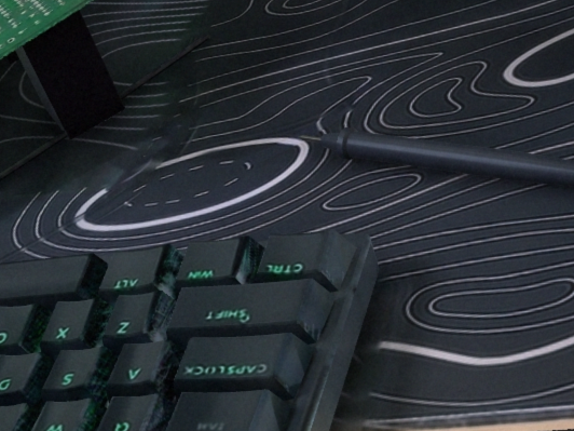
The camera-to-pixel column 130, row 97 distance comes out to 53.1 cm.
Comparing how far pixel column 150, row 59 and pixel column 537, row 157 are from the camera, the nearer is pixel column 537, row 157.
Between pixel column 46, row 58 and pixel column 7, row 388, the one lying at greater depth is pixel column 46, row 58.
